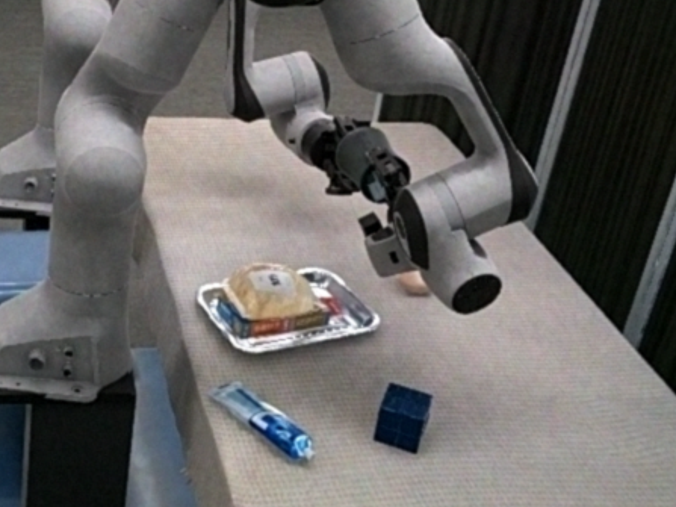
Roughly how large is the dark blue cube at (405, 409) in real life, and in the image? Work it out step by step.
True size ≈ 8.0 cm
Edges: (393, 446), (412, 389)
Size in pixels = √((412 − 393)² + (446 − 389)²) = 60 px
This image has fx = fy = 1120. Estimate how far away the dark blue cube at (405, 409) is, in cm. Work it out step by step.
Distance from the camera = focal length × true size ÷ size in pixels = 1120 × 8.0 ÷ 60 = 149.3 cm
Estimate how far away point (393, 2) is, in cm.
129.1
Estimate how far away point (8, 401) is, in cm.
146.8
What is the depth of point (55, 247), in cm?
144.1
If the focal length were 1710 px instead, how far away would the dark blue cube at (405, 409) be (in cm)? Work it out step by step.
Distance from the camera = focal length × true size ÷ size in pixels = 1710 × 8.0 ÷ 60 = 228.0 cm
